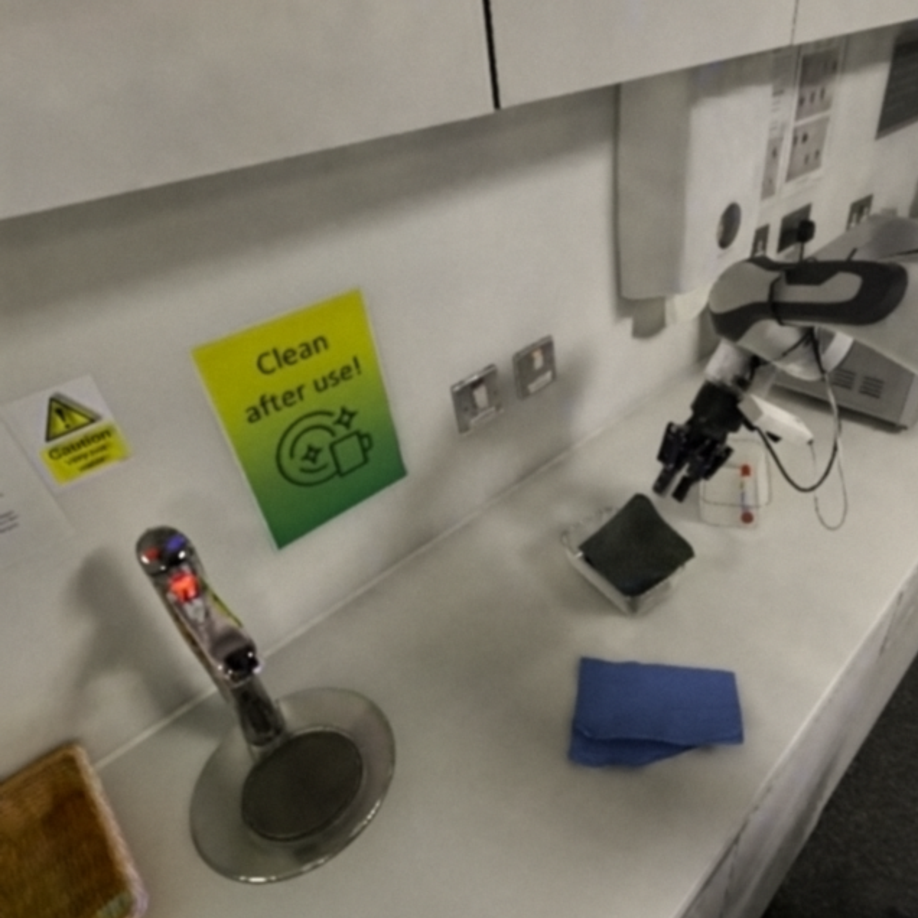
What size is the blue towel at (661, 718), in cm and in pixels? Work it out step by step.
Actual span ≈ 19.3 cm
Opposite edges: (574, 711), (743, 725)
Apparent span = √((743 − 574)² + (725 − 711)²) = 170 px
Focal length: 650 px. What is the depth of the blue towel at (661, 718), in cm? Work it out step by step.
Depth = focal length × actual span ÷ apparent span = 650 × 19.3 ÷ 170 = 73.8 cm
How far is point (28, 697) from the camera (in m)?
0.67
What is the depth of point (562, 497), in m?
1.10
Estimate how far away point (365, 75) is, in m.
0.40
